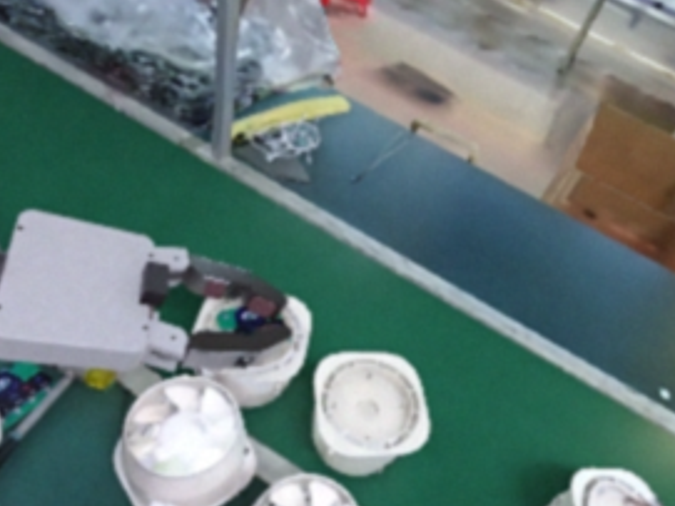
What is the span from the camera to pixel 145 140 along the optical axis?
1037 millimetres

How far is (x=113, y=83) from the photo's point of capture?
3.735ft

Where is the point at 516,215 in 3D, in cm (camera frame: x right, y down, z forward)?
(41.1, -8.1, 111.9)

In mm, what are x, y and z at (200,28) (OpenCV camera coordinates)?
(-253, -425, 1052)

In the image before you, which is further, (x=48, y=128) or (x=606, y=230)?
(x=606, y=230)

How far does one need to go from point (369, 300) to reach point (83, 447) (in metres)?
0.46

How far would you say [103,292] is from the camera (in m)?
0.53

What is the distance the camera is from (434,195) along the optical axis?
110.5 centimetres

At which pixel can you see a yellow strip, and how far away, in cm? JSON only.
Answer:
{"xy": [322, 105], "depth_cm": 121.8}

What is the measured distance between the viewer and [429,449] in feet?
2.24

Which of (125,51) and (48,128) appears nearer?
(48,128)

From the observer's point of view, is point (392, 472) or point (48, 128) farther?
point (48, 128)

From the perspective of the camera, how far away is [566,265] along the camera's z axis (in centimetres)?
102.9

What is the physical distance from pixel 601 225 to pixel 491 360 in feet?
2.58

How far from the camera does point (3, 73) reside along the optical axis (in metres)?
1.09

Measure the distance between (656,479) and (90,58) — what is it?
1.32 metres

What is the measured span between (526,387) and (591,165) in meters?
1.35

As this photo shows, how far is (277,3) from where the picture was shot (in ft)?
3.64
